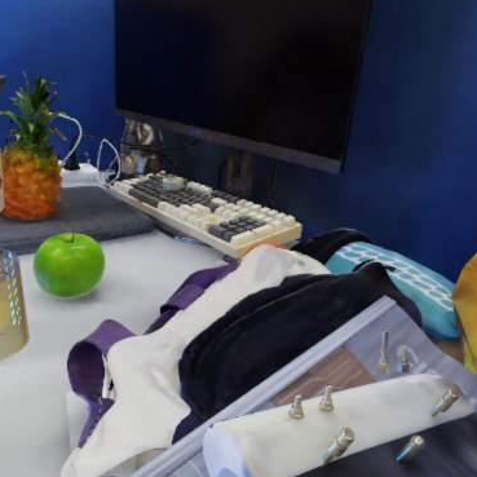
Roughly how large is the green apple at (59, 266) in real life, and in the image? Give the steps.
Real size ≈ 8.0 cm
Opposite edges: (33, 272), (104, 258)
Size in the image = √((104 - 33)² + (272 - 258)²) = 72 px
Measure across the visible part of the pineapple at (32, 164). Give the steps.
Real size ≈ 19.8 cm
Opposite edges: (30, 87), (35, 218)
Size in the image = √((35 - 30)² + (218 - 87)²) = 131 px
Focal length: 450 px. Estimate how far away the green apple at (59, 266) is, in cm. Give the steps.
Depth = focal length × real size / size in the image = 450 × 8.0 / 72 = 50.0 cm
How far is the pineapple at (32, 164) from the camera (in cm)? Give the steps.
Depth = focal length × real size / size in the image = 450 × 19.8 / 131 = 68.0 cm
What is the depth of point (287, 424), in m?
0.22
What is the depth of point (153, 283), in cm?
59.4
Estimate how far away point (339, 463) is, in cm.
21.0
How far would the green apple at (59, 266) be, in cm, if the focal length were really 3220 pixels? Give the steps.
Depth = focal length × real size / size in the image = 3220 × 8.0 / 72 = 357.8 cm
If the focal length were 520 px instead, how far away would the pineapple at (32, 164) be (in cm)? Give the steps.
Depth = focal length × real size / size in the image = 520 × 19.8 / 131 = 78.6 cm
